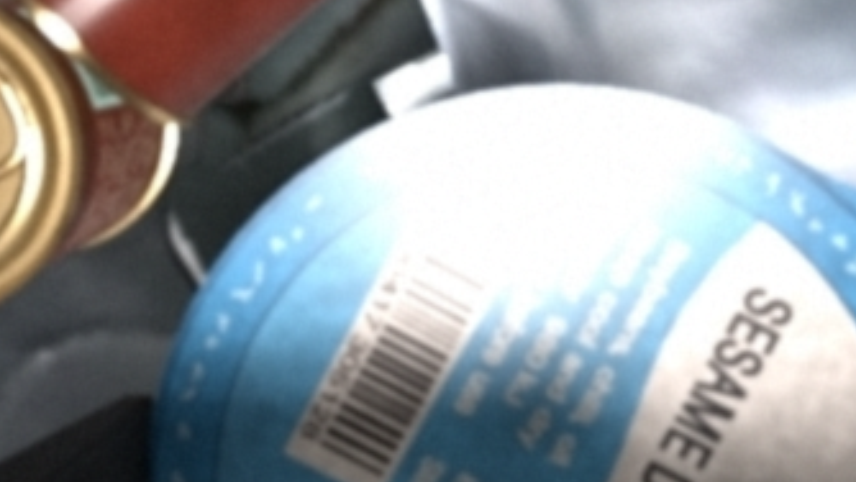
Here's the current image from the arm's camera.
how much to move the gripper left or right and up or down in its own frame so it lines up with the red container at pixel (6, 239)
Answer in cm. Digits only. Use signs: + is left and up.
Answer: +8.5, -1.7
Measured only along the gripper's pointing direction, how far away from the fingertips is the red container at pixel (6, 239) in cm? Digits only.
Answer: 7.7
